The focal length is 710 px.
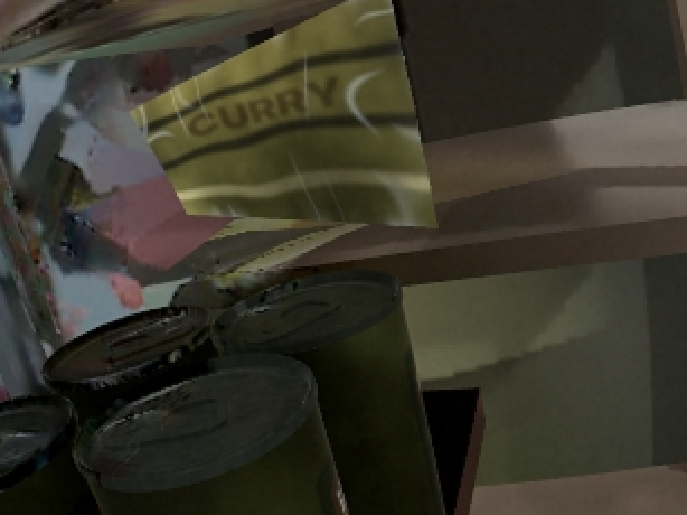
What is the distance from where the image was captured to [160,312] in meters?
0.221

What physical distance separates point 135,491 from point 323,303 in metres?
0.087

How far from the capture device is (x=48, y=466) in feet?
0.450

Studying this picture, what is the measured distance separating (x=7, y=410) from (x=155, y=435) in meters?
0.063

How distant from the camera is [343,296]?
0.652ft

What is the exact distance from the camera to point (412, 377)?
187mm

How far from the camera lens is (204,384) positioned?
161 mm

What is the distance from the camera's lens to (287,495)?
12.7 cm

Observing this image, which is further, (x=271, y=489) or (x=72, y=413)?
(x=72, y=413)

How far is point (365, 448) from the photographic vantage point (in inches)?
6.89

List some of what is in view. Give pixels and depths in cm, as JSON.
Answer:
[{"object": "can", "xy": [233, 471], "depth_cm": 12.0}]

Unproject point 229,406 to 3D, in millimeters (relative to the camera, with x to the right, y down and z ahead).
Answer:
(-24, 31, 142)

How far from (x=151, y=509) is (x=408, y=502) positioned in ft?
0.283

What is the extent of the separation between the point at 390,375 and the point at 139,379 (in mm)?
64

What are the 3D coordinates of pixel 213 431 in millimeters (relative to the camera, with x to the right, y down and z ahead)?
(-26, 34, 135)

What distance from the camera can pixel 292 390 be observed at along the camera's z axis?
14.5 centimetres
